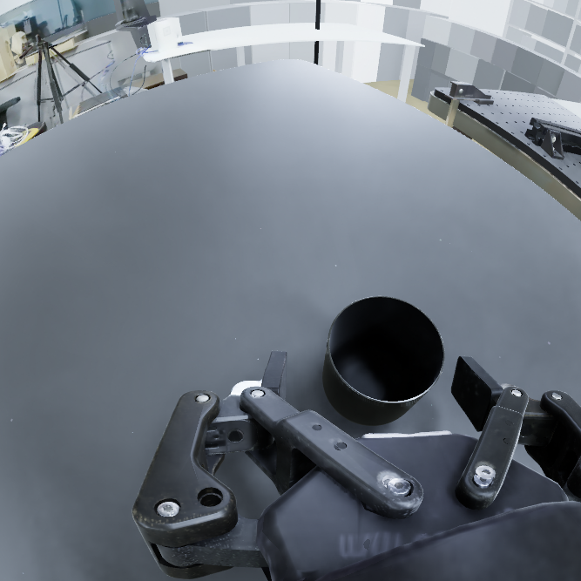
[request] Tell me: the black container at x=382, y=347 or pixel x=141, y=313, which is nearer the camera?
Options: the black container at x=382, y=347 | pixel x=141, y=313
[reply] the black container at x=382, y=347
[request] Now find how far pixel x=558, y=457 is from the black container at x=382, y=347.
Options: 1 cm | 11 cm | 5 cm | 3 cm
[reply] 11 cm
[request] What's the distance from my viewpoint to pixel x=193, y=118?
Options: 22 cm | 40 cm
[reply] 40 cm
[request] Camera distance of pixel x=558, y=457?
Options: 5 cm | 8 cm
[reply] 8 cm
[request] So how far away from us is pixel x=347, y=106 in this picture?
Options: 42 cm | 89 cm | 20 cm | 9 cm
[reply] 42 cm
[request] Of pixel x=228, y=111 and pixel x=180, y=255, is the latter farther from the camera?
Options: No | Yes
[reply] No
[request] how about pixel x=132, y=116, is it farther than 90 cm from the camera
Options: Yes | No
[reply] No
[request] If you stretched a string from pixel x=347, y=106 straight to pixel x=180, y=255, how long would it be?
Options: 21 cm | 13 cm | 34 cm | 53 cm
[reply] 34 cm
